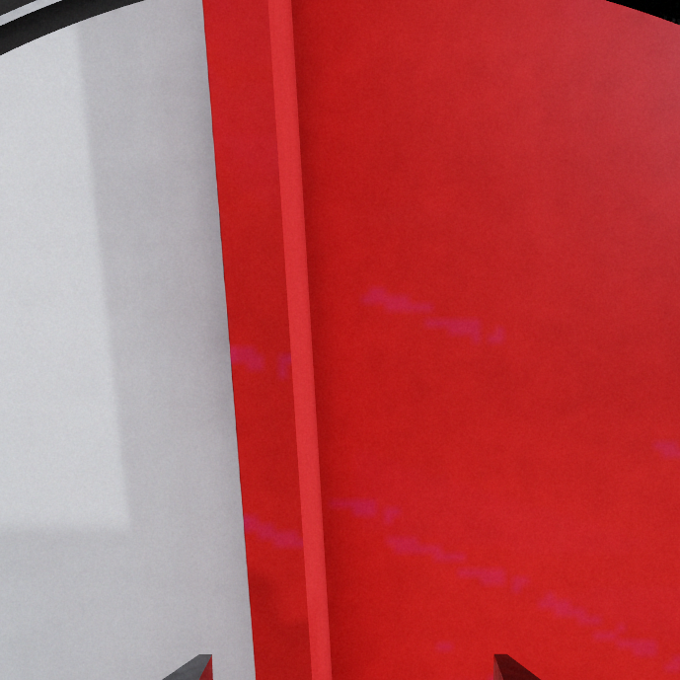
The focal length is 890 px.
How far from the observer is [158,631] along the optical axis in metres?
0.169

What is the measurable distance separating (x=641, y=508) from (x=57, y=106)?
4.77 inches

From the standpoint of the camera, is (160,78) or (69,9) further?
(160,78)

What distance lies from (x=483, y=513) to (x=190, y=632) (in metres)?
0.059

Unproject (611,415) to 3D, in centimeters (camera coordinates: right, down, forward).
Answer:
(4.7, 1.3, 15.3)

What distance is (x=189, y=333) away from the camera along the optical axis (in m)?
0.157

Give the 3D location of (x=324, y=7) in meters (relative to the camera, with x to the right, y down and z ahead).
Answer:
(-0.002, -0.052, 0.141)

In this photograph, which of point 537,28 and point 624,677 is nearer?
point 537,28

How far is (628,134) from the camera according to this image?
14.3 centimetres

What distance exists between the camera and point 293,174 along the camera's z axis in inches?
5.18

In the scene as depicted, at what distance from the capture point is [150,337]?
157mm

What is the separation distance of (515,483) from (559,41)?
7.4 centimetres

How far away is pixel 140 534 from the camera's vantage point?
0.165 meters

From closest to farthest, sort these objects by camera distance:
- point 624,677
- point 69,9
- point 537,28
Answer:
point 69,9 → point 537,28 → point 624,677

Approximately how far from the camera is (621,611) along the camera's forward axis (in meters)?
0.160

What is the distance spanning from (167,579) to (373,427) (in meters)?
0.049

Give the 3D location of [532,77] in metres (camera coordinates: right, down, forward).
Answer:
(0.031, -0.042, 0.142)

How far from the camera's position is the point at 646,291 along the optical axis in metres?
0.148

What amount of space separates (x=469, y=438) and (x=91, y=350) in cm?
6.8

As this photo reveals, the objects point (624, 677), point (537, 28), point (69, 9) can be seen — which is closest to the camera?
point (69, 9)

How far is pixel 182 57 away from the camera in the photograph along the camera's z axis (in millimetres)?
148

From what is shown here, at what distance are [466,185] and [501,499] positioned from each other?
0.181 ft
